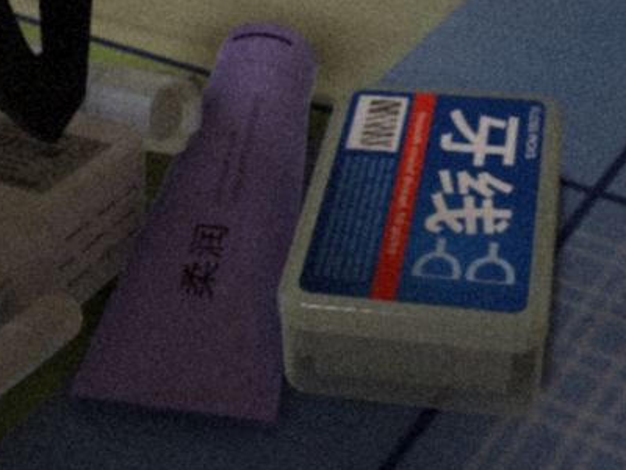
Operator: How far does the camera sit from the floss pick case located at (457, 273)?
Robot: 27.1 cm
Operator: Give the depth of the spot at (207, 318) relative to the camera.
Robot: 28.9 cm
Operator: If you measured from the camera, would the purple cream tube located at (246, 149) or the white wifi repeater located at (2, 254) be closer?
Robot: the white wifi repeater
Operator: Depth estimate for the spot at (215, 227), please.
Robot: 30.4 cm
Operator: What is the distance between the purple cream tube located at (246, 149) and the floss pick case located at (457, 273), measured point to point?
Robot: 7.2 cm
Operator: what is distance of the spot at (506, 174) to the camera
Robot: 29.7 cm
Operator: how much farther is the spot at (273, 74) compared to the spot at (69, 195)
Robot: 5.5 cm
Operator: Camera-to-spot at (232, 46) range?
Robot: 34.5 cm
